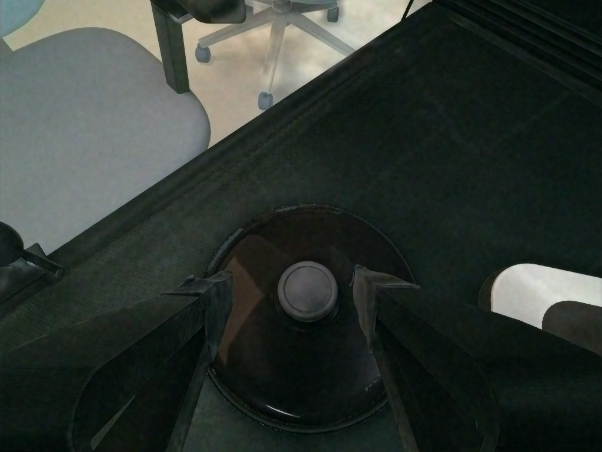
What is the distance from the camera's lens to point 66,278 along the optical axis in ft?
0.607

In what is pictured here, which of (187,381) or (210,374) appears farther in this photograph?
(210,374)

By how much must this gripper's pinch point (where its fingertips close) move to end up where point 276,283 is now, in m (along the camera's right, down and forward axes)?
(-0.008, 0.010, 0.040)

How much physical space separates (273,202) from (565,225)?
0.558 ft

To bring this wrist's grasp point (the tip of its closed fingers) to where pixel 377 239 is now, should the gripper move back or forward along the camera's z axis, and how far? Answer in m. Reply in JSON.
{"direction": "forward", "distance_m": 0.055}

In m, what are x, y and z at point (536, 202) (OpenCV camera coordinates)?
(0.140, -0.014, 0.205)

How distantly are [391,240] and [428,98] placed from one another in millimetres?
117

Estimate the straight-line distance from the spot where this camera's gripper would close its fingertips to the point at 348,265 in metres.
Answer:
0.054

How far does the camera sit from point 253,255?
0.176m

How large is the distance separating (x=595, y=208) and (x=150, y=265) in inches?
10.18

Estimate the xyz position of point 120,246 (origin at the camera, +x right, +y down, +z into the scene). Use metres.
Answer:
(-0.101, 0.011, 0.194)

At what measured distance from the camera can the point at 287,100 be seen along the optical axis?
0.245 metres

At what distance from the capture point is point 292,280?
0.154m

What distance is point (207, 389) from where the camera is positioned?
16.1 cm

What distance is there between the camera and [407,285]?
96 millimetres

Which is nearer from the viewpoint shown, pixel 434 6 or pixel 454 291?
pixel 454 291

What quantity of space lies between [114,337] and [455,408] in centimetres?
7.7

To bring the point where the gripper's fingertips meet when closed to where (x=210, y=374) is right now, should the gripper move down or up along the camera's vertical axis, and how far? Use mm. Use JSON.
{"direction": "down", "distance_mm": 50}

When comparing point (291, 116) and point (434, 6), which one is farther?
point (434, 6)

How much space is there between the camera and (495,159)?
22.0 centimetres

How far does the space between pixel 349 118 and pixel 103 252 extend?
174 millimetres

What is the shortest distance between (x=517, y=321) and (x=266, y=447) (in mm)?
127

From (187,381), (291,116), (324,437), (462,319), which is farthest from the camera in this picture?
(291,116)

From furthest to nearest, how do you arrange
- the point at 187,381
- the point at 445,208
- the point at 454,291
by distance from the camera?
the point at 445,208 > the point at 454,291 > the point at 187,381

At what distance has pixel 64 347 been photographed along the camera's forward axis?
60 millimetres

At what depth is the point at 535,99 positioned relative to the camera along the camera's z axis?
243 millimetres

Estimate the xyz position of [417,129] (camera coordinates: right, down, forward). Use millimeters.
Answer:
(78, -65, 231)
